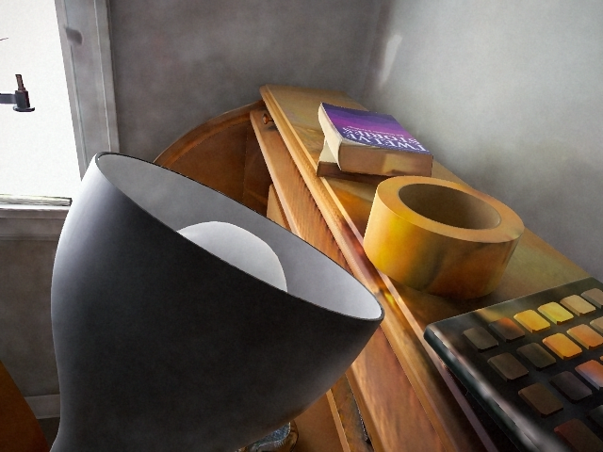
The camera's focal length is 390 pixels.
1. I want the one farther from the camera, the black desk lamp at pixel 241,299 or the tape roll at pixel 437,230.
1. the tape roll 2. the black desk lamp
1
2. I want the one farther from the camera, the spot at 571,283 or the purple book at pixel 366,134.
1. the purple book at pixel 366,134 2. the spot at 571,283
1
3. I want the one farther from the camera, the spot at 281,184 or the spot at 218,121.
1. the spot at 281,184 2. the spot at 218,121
2
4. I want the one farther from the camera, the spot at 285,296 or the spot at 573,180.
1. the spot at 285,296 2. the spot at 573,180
2
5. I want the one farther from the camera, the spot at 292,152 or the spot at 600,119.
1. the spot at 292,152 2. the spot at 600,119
1
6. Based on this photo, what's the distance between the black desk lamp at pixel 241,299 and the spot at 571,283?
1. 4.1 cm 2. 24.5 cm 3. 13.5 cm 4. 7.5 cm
2
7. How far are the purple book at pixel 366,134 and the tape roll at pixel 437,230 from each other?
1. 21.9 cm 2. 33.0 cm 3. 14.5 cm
1
